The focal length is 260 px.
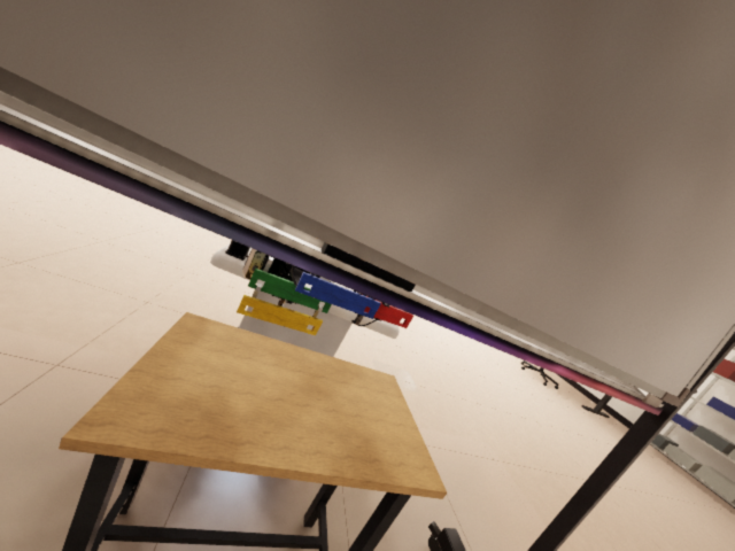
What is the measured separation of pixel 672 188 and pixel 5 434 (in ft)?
5.73

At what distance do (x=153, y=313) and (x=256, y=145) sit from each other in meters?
1.69

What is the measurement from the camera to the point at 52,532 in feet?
2.13

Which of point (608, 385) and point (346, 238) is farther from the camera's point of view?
point (608, 385)

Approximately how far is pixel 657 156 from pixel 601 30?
220 mm

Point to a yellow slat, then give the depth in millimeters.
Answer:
(289, 317), 512 millimeters

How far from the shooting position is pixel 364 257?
352 millimetres

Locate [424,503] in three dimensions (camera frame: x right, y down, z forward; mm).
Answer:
(269, 1078, 1220)

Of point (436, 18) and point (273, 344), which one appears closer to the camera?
point (436, 18)

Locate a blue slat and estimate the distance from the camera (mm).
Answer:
(342, 300), 480 mm

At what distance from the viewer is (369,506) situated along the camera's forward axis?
1.08m

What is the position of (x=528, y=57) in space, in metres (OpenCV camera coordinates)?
(0.207, -0.279, 0.330)

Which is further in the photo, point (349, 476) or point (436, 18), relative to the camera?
point (349, 476)

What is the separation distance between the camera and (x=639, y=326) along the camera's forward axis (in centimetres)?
52.0

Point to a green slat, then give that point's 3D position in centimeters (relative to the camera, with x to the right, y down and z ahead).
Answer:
(287, 287), at (-15.2, 2.3, 49.1)

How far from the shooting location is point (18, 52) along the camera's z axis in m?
0.23

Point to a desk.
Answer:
(287,421)

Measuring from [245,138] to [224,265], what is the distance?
1.983 feet

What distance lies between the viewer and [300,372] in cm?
65.6

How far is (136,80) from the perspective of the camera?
0.833 feet

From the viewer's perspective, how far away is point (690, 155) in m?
0.43
